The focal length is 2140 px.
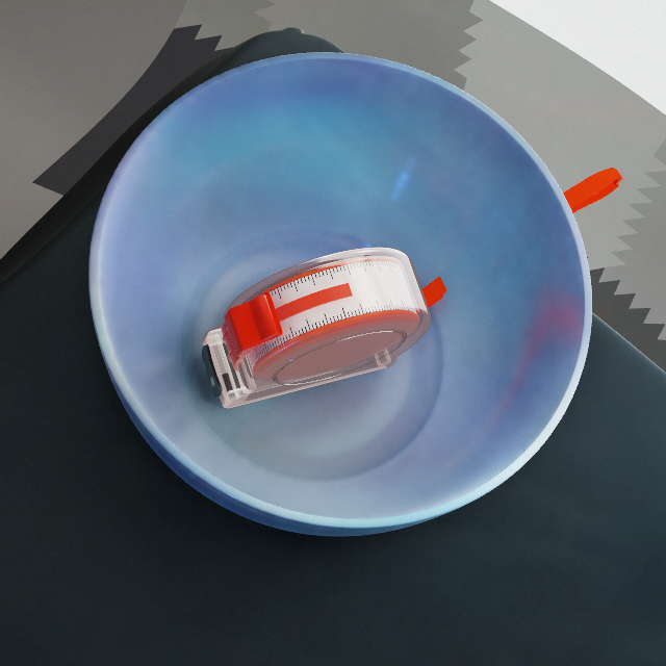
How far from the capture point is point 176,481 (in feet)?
2.204

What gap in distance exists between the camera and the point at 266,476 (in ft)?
2.175

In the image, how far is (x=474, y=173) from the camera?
0.673 meters

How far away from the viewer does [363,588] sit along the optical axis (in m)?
0.670

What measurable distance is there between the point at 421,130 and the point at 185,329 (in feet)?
0.320

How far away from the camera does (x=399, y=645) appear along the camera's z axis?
2.183 ft

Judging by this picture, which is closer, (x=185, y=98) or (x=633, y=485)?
(x=185, y=98)

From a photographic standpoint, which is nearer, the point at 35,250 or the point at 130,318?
the point at 130,318

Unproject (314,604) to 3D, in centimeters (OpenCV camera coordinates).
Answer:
(-0.6, 8.4, 66.6)

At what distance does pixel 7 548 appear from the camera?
25.81 inches

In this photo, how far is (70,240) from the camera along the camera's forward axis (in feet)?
2.276

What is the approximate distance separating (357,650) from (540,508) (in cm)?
7.7

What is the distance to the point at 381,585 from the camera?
671mm

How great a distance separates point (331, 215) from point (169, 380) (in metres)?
0.079

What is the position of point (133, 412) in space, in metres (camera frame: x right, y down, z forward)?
(-0.056, 0.022, 0.600)

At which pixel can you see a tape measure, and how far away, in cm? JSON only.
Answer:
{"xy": [332, 318], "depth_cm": 62.3}

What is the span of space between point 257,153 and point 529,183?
0.088m
